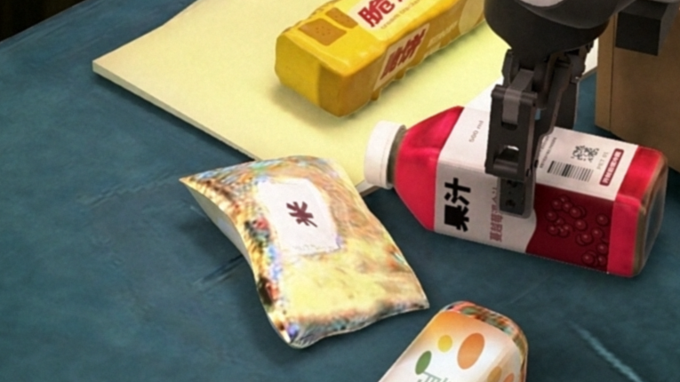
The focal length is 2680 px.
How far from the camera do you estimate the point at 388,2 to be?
177.0 centimetres

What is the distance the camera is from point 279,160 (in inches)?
66.01

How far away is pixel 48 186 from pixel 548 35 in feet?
1.177

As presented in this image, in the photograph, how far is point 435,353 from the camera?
1.502 m

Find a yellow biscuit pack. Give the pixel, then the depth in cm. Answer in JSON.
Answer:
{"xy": [340, 59], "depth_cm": 172.5}

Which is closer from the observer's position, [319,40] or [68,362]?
[68,362]

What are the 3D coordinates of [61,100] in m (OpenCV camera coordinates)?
(-0.185, -0.060, 1.780)

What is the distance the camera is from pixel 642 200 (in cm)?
161.0

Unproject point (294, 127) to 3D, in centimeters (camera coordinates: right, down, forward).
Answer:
(-3.0, -4.1, 174.7)

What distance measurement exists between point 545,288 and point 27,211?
33.0 centimetres

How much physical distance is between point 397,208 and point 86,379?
9.59 inches

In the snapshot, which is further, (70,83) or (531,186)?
(70,83)

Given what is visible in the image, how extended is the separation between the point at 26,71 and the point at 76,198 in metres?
0.141

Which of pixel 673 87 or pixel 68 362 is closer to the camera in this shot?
pixel 68 362

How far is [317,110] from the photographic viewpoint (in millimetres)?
1760

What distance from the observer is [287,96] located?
5.809ft

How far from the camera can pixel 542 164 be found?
1633 millimetres

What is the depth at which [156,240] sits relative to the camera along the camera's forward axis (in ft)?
5.483
